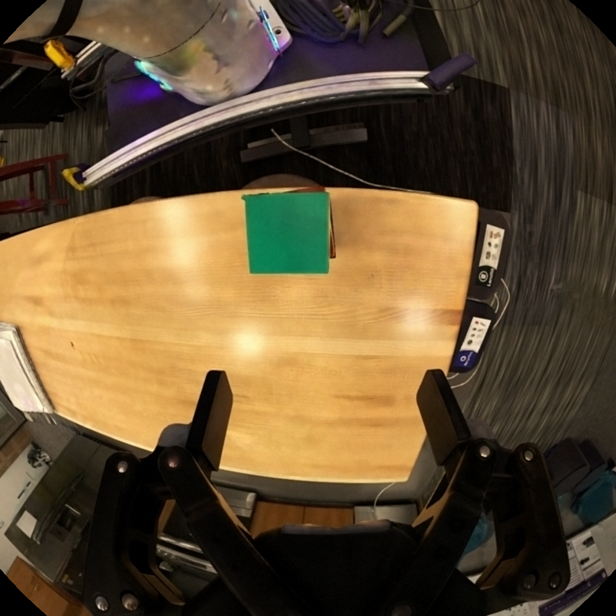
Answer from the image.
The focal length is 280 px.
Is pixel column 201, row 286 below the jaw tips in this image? no
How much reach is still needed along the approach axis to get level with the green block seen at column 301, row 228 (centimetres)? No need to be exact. 5
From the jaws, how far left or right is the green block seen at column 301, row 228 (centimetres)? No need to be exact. left: 1
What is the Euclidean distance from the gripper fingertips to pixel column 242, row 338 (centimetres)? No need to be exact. 32
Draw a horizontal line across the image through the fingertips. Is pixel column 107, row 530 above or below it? below
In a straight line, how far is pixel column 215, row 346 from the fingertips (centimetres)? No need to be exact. 35
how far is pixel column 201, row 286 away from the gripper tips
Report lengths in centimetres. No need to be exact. 32
